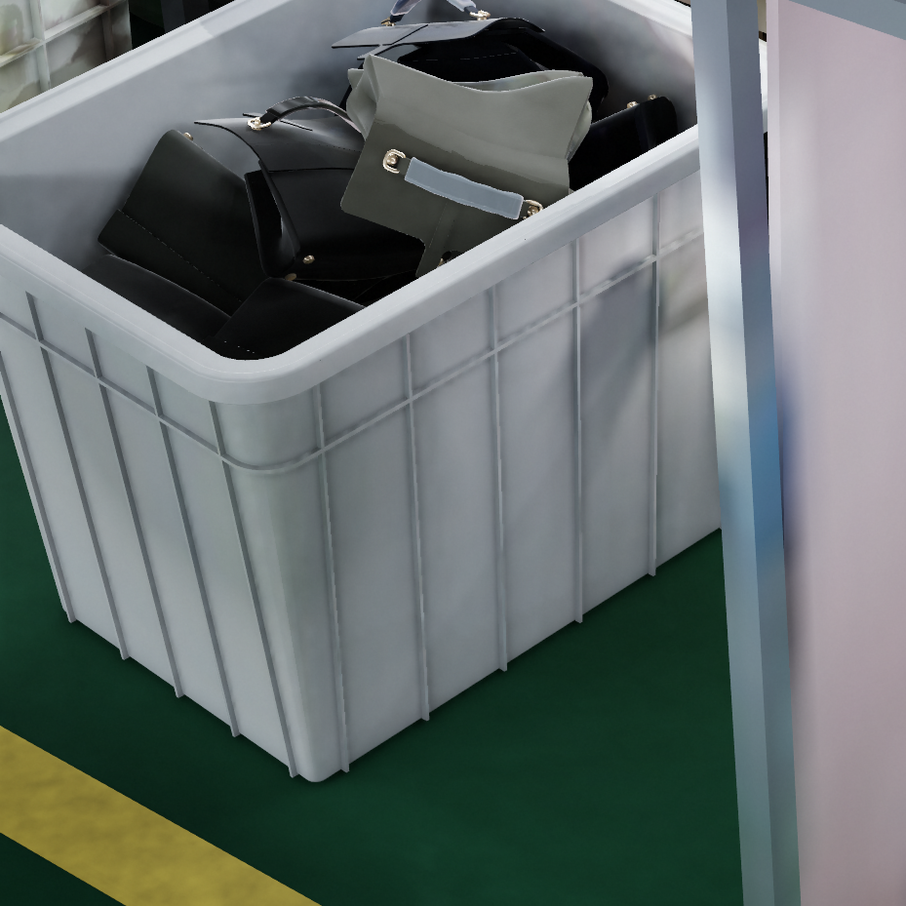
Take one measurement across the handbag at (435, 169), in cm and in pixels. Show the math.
Actual size ≈ 22.5 cm
Edges: (358, 161), (569, 184)
Size in pixels = √((569 − 358)² + (184 − 161)²) = 212 px
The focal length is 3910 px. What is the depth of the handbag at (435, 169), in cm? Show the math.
Distance from the camera = focal length × actual size ÷ size in pixels = 3910 × 22.5 ÷ 212 = 415.0 cm
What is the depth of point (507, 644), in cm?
435.0
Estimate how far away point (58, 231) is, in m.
4.345
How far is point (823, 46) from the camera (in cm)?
308.6
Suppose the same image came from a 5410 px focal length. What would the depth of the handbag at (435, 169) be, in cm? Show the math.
Distance from the camera = focal length × actual size ÷ size in pixels = 5410 × 22.5 ÷ 212 = 574.2 cm
